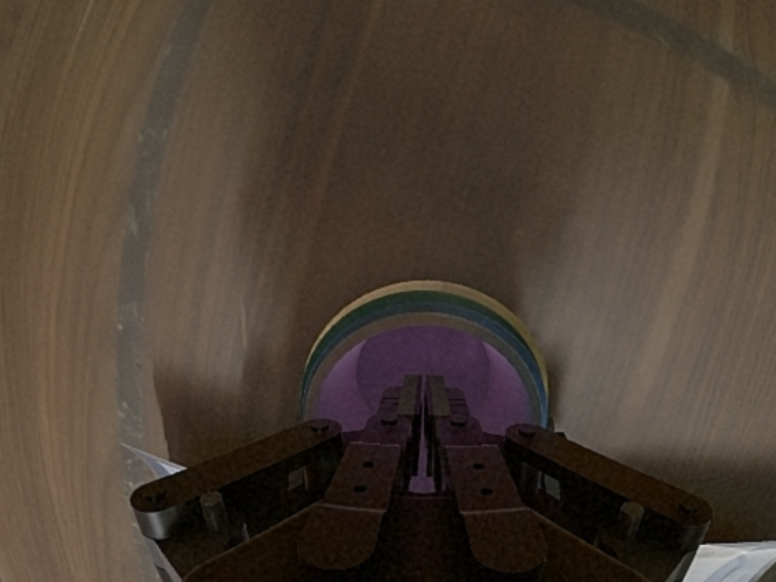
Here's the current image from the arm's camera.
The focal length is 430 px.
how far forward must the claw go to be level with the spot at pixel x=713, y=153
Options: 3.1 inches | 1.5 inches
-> 1.5 inches
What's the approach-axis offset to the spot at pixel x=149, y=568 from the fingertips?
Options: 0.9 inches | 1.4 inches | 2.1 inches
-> 1.4 inches
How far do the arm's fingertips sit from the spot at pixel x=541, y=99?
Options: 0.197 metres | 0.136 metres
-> 0.136 metres
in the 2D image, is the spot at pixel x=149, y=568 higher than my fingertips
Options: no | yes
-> no
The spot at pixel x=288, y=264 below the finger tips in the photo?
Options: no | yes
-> no
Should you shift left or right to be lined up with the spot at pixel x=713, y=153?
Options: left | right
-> right
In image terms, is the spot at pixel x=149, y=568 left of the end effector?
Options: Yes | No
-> Yes
